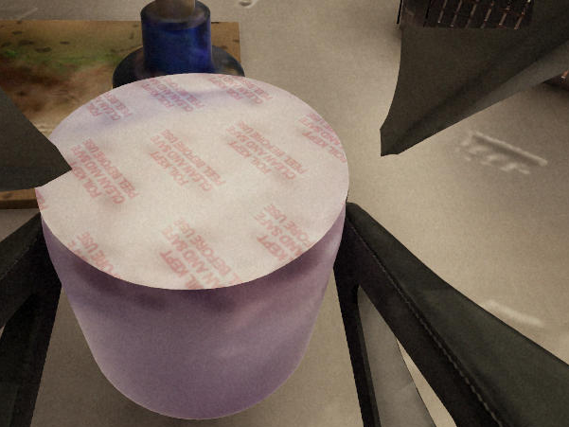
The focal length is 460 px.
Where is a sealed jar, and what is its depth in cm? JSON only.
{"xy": [162, 302], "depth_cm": 7.2}
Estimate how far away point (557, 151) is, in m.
0.255
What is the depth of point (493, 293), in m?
0.191
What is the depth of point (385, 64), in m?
0.319
